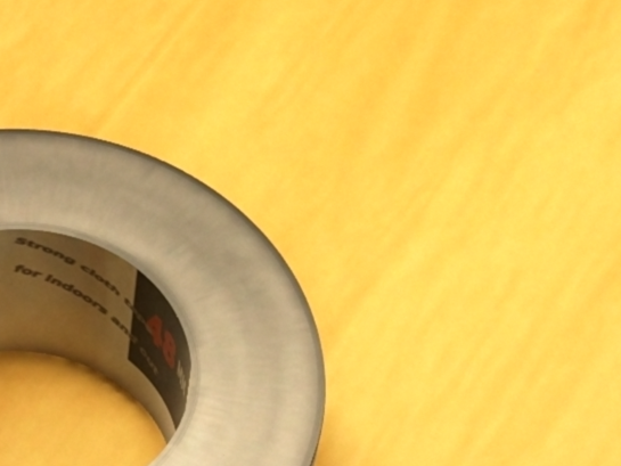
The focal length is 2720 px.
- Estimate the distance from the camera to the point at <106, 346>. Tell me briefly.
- Roughly 23.7 inches from the viewpoint.
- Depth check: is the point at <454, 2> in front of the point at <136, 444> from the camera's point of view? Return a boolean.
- False
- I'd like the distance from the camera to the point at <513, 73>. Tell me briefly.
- 26.8 inches or so.
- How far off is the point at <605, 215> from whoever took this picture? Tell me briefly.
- The camera is 25.8 inches from the point at <605, 215>.
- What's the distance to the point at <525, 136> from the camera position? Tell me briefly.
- 26.3 inches.
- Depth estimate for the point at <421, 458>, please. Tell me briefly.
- Its depth is about 23.9 inches.
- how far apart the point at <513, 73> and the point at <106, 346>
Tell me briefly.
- Approximately 5.5 inches.
